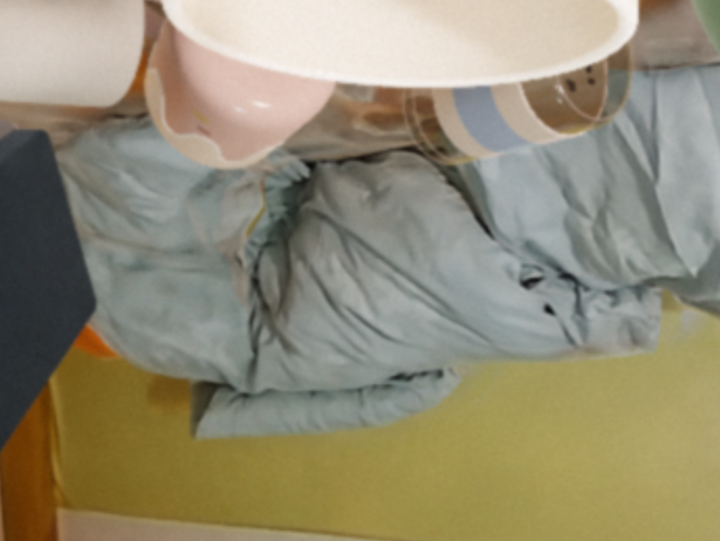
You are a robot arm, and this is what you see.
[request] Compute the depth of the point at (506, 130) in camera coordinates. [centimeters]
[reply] Close to 41.6 cm.
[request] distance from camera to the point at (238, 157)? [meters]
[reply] The camera is 0.398 m from the point at (238, 157).
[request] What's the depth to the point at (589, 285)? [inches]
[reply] Estimated at 27.1 in.
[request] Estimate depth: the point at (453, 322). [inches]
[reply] Approximately 28.3 in.
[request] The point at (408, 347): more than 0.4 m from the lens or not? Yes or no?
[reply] Yes.
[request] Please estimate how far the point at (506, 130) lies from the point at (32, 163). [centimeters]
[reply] My estimate is 37.1 cm.
